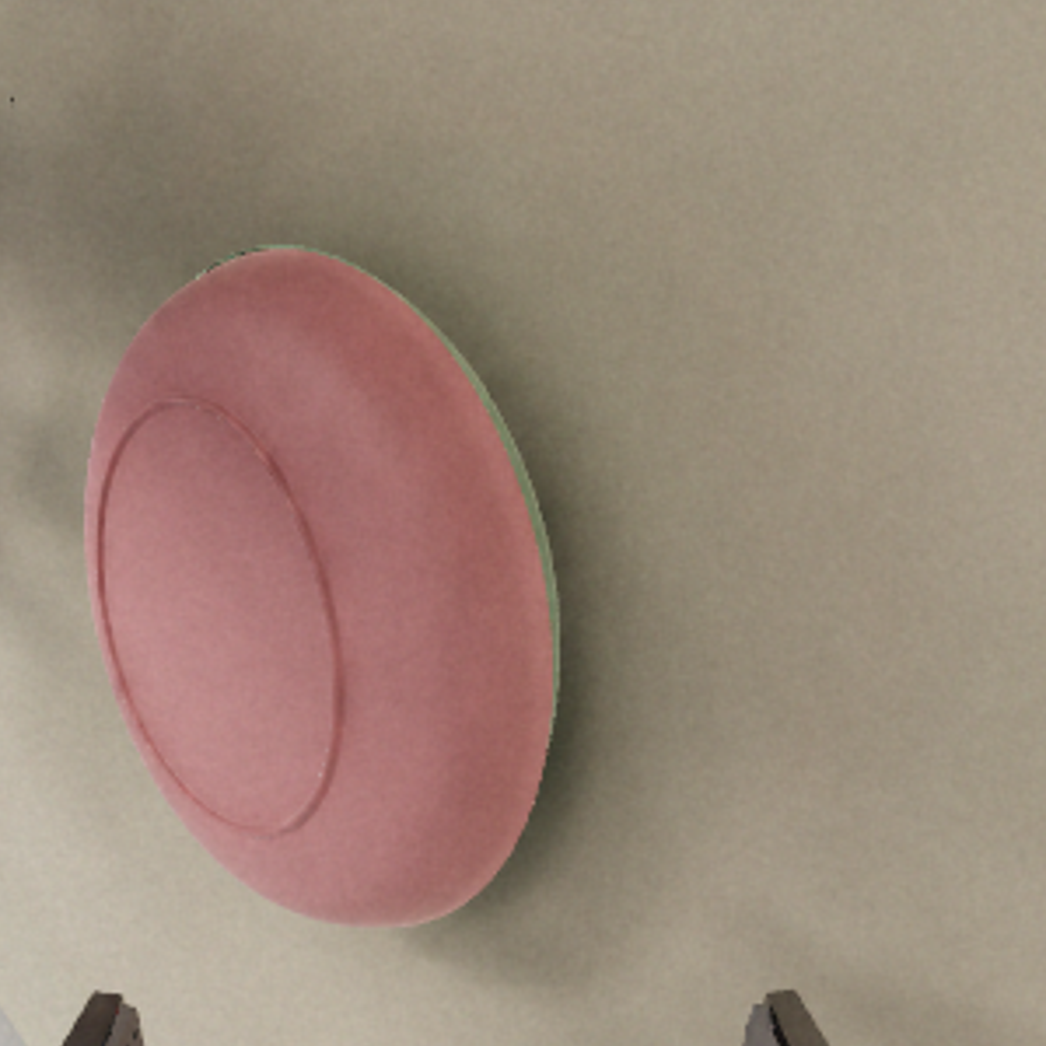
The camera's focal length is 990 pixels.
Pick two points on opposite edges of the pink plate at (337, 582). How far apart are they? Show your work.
Real span ≈ 17.2 cm
Edges: (234, 259), (400, 926)
Span in pixels = sqrt((400 - 234)^2 + (926 - 259)^2) = 687 px
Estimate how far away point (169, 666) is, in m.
0.270
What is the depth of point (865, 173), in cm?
17.2
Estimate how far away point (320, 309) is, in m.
0.222
